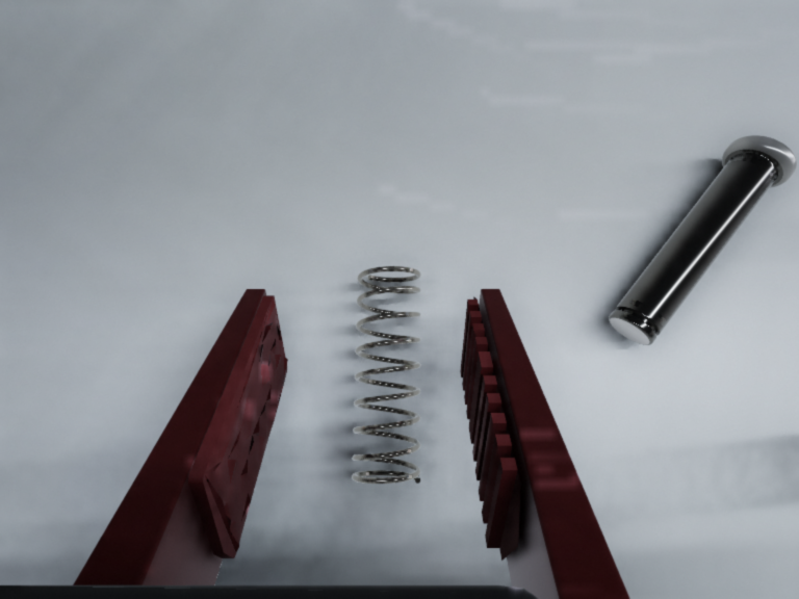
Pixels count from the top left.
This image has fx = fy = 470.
can u tell if the point at <779, 397> is left or right of gripper

Right.

What lateral offset separates the silver metal pin at <680, 275> from the gripper's fingertips?

Right 7.4 centimeters.

How far is the point at <470, 124> from my fingertips?

7.2 centimeters.

I want to know the distance between the gripper fingertips and the point at <493, 245>.

4.6 centimeters.

What's the remaining forward stroke to the silver metal pin at <680, 275>?

1.7 centimeters.

